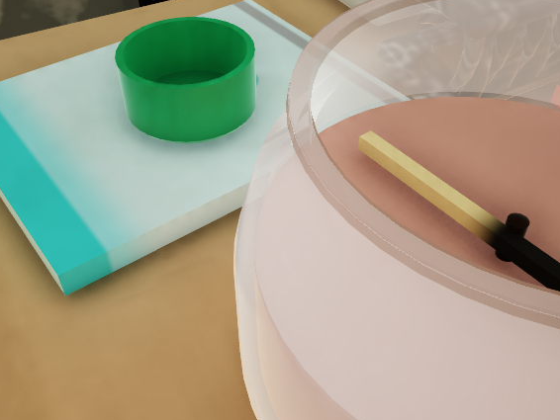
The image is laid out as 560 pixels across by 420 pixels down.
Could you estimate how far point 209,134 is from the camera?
13.4 cm

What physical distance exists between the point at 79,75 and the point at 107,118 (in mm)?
21

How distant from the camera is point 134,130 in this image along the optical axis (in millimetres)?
140

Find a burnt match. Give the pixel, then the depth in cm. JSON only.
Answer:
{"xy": [497, 240], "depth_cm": 7.4}

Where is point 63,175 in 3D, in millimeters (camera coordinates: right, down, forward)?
(-45, -7, 129)

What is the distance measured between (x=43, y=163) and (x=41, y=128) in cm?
1.3

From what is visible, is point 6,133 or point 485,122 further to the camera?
point 6,133

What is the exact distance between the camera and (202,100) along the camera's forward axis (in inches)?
5.03

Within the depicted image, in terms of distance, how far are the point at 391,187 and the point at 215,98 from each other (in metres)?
0.056

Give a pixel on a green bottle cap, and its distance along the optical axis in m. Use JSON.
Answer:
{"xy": [209, 85], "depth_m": 0.126}

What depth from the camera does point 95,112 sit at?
0.475ft

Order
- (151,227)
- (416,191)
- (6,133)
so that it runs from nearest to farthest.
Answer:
(416,191) → (151,227) → (6,133)

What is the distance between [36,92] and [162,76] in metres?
0.031

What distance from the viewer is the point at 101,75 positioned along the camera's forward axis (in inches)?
6.14

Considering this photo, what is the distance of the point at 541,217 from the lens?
0.082m

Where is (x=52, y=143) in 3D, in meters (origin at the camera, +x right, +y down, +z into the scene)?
(-0.050, -0.015, 0.137)

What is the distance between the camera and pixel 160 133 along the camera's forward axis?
134 millimetres

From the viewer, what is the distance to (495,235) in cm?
7.4

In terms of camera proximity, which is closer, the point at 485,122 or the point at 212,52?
the point at 485,122
